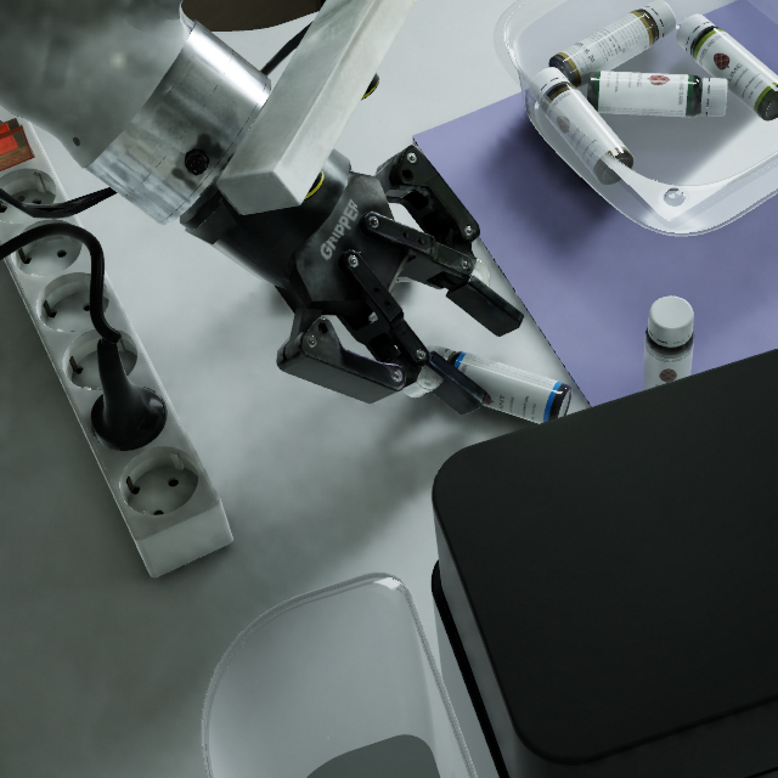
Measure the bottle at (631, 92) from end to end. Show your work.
Real span ≈ 6.4 cm
Edge pixels: (587, 91), (701, 96)
Span in the image = sqrt((701 - 587)^2 + (96 - 91)^2) = 114 px
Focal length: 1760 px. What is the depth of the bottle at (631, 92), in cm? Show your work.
Depth = focal length * real span / span in the image = 1760 * 6.4 / 114 = 98.8 cm
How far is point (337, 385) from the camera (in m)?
0.86
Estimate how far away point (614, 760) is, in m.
0.51
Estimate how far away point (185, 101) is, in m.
0.80
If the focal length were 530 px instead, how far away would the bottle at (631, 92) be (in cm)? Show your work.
Depth = focal length * real span / span in the image = 530 * 6.4 / 114 = 29.8 cm
